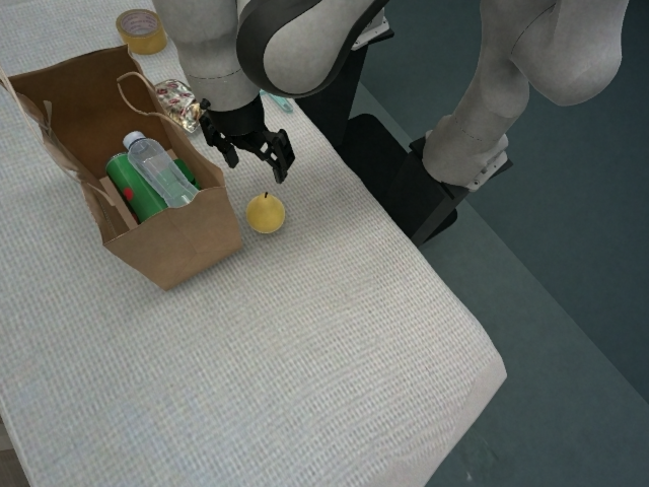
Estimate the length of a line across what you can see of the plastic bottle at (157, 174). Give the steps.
Actual size ≈ 5.6 cm
Opposite edges: (149, 182), (173, 161)
Size in pixels = √((173 − 149)² + (182 − 161)²) = 32 px
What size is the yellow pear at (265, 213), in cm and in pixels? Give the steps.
Actual size ≈ 7.3 cm
Opposite edges: (252, 227), (279, 199)
Size in pixels = √((279 − 252)² + (227 − 199)²) = 39 px
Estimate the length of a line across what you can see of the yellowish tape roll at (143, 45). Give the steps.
Actual size ≈ 11.1 cm
Opposite edges: (131, 9), (152, 54)
Size in pixels = √((152 − 131)² + (54 − 9)²) = 50 px
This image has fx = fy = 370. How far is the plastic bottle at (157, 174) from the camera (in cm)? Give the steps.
Depth = focal length × actual size ÷ size in pixels = 370 × 5.6 ÷ 32 = 64.8 cm
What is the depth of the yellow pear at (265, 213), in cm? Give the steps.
Depth = focal length × actual size ÷ size in pixels = 370 × 7.3 ÷ 39 = 69.3 cm
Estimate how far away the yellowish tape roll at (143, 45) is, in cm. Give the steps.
Depth = focal length × actual size ÷ size in pixels = 370 × 11.1 ÷ 50 = 82.1 cm
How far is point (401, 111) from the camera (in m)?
1.934
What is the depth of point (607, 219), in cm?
185.0
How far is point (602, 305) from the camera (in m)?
1.638
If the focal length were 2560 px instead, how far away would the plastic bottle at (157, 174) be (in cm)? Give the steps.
Depth = focal length × actual size ÷ size in pixels = 2560 × 5.6 ÷ 32 = 448.0 cm
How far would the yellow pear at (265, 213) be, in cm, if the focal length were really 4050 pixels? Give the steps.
Depth = focal length × actual size ÷ size in pixels = 4050 × 7.3 ÷ 39 = 758.1 cm
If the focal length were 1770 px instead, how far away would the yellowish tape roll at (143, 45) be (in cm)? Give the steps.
Depth = focal length × actual size ÷ size in pixels = 1770 × 11.1 ÷ 50 = 392.9 cm
